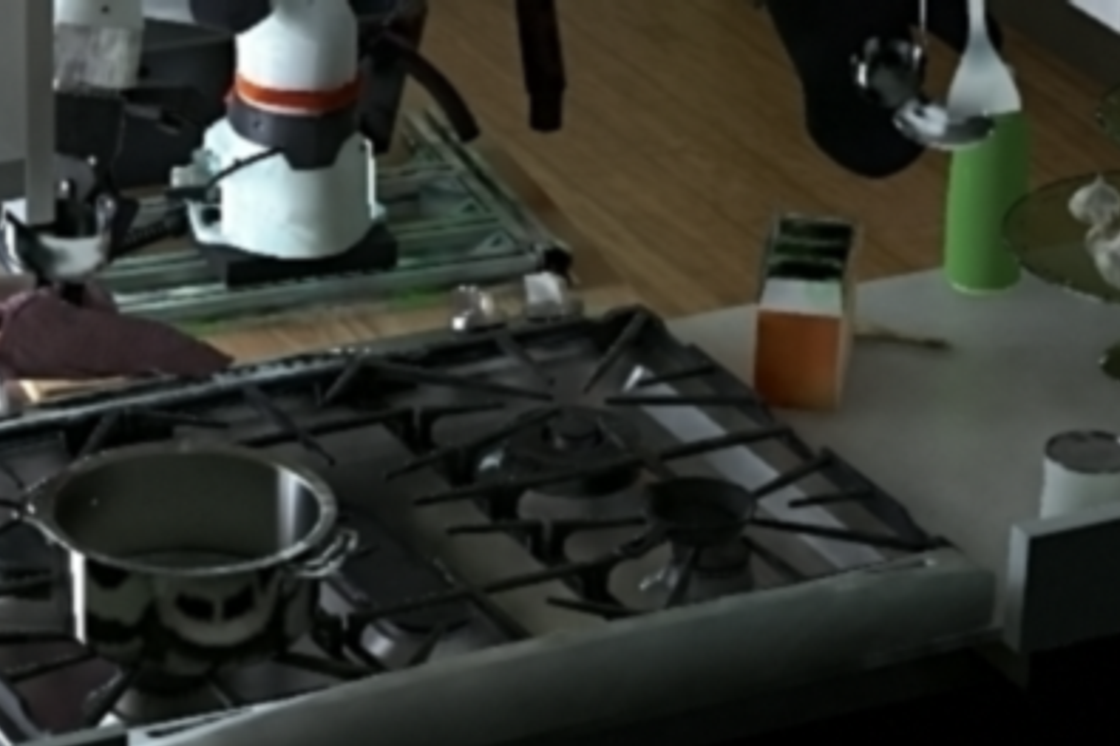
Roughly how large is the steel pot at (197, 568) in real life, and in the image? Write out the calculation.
Real size ~ 22.8 cm
Edge pixels: (54, 610), (333, 493)
Size in pixels = sqrt((333 - 54)**2 + (610 - 493)**2) = 303 px
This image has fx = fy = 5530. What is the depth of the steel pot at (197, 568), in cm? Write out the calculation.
Distance = focal length * real size / size in pixels = 5530 * 22.8 / 303 = 416.1 cm
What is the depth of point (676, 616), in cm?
414.8
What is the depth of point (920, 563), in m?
4.292
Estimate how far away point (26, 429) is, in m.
4.476
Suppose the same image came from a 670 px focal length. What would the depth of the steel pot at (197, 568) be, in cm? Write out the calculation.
Distance = focal length * real size / size in pixels = 670 * 22.8 / 303 = 50.4 cm
